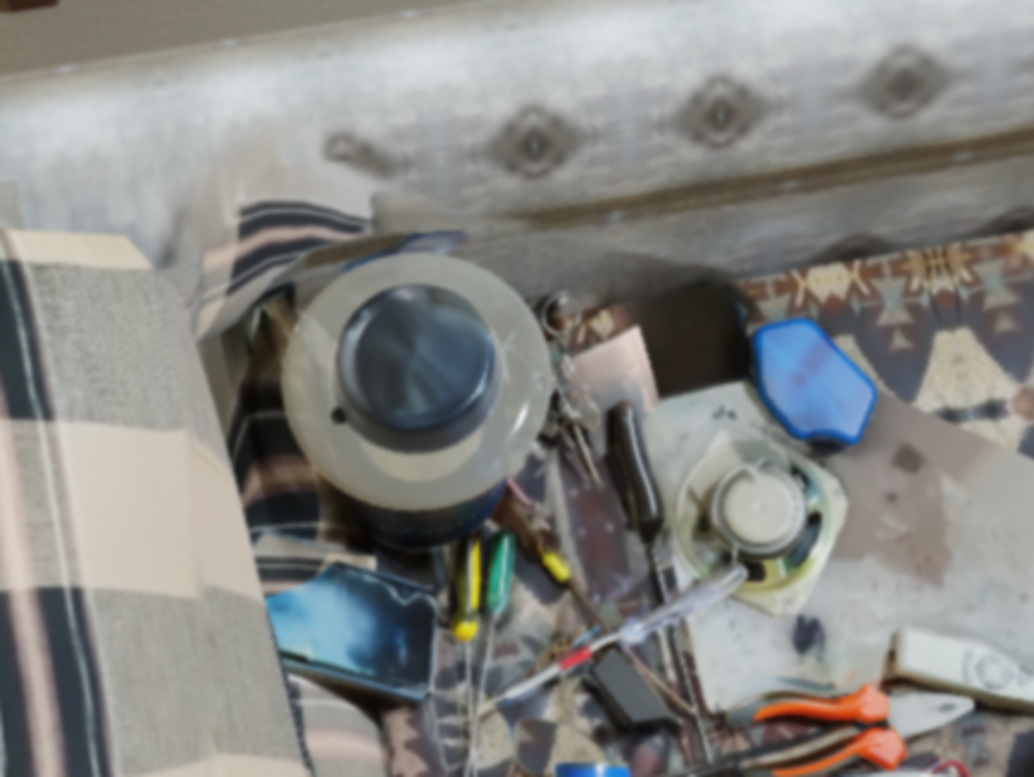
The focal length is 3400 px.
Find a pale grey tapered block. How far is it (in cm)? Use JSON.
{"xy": [937, 659], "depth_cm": 214.2}
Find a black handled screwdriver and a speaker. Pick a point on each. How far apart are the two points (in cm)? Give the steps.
Black handled screwdriver: at (646, 485), depth ≈ 215.8 cm
Speaker: at (763, 489), depth ≈ 214.5 cm
Gap in the image plane ≈ 7.3 cm
Depth gap = 215.8 − 214.5 = 1.3 cm
Straight-line distance = √(gap in the image plane² + depth gap²) = √(7.3² + 1.3²) = 7.4 cm
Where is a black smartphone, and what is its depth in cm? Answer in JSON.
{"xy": [389, 654], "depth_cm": 210.8}
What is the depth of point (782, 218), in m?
2.137
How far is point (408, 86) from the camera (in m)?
1.954
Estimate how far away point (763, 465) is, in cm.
215.1
